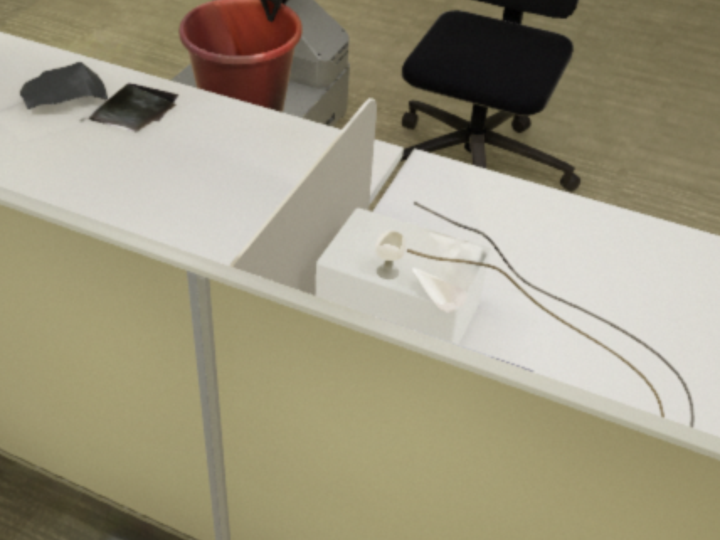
### So how far away from us is pixel (x=145, y=105) in this picture in centimetres?
209 cm

### Distance from camera: which is greater, the swivel chair located at (x=450, y=66) or the dark grey crumpled sheet located at (x=84, y=79)?
the swivel chair

### Distance from the dark grey crumpled sheet located at (x=84, y=79) to pixel (x=412, y=118) in centimetres?
151 cm

### Which one's further back, pixel (x=412, y=118) or pixel (x=273, y=29)?
pixel (x=412, y=118)

